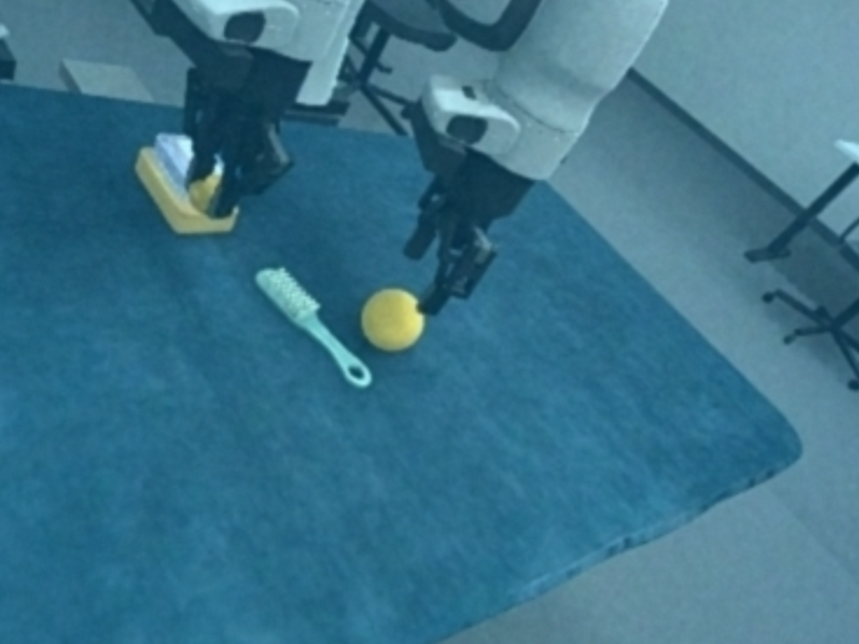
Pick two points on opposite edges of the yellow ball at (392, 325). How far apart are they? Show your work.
True span: about 6.2 cm
Edges: (392, 289), (392, 349)
Span in pixels = 349 - 289 = 60 px
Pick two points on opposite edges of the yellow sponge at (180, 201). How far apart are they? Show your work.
True span: about 11.7 cm
Edges: (135, 169), (221, 230)
Span in pixels = sqrt((221 - 135)^2 + (230 - 169)^2) = 105 px
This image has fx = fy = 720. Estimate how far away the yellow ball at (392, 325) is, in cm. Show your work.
Depth = focal length * true span / span in pixels = 720 * 6.2 / 60 = 74.4 cm
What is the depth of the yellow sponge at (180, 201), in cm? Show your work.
Depth = focal length * true span / span in pixels = 720 * 11.7 / 105 = 80.2 cm
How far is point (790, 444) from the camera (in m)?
1.051
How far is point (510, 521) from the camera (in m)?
0.677
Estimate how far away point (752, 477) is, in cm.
93.7
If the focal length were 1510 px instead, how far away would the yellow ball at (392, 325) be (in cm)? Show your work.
Depth = focal length * true span / span in pixels = 1510 * 6.2 / 60 = 156.0 cm
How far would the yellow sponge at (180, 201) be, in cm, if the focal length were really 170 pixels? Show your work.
Depth = focal length * true span / span in pixels = 170 * 11.7 / 105 = 18.9 cm
